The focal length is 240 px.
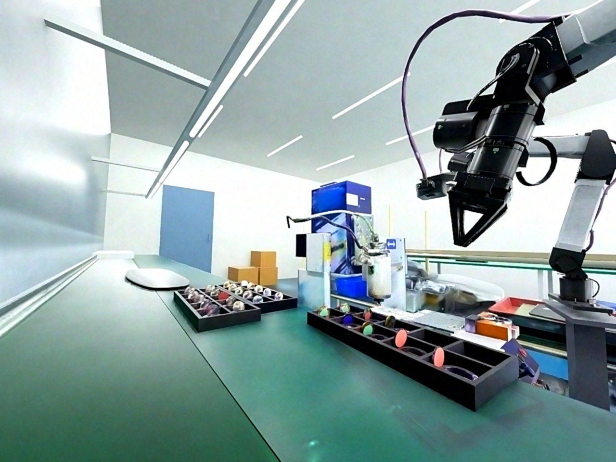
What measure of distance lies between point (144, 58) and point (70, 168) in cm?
77.1

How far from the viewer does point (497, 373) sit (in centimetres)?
30.3

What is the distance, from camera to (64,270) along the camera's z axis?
123.3 centimetres

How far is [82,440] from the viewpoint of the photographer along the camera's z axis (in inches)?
8.78

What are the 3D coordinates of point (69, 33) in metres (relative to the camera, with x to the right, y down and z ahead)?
(-0.783, -0.647, 0.775)

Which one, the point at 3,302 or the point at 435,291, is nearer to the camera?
the point at 3,302

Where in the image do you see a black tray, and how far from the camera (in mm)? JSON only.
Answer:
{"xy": [279, 306], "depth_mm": 663}

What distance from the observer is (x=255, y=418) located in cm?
25.2

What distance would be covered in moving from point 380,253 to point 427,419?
1.270 ft

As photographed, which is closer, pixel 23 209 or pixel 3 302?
pixel 3 302

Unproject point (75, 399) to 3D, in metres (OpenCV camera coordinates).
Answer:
(-0.275, 0.200, 0.280)

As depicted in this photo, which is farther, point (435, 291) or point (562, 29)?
point (435, 291)

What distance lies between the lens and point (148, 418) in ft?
0.825

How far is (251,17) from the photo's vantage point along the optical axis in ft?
2.244

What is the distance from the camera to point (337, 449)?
0.709 feet

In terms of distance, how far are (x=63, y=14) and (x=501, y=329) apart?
1.812 m

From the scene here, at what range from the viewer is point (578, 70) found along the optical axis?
0.967 ft

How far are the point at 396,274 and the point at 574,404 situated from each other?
68.5 cm
